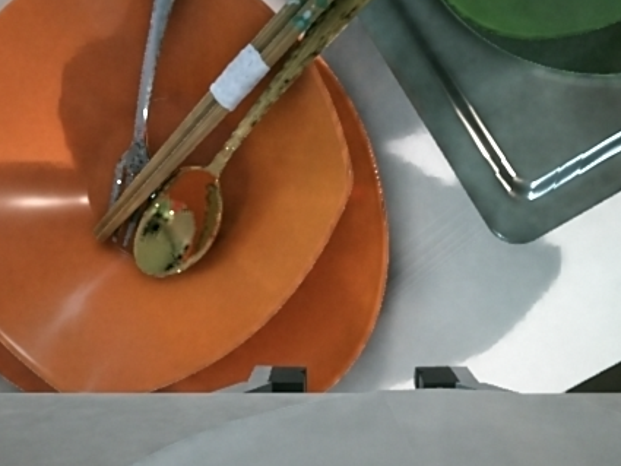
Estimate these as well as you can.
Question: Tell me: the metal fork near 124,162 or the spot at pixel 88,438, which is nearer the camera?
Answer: the spot at pixel 88,438

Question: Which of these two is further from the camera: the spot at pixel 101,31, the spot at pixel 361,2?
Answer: the spot at pixel 101,31

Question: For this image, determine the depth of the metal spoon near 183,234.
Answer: around 296 mm

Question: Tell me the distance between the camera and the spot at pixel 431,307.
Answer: around 287 mm

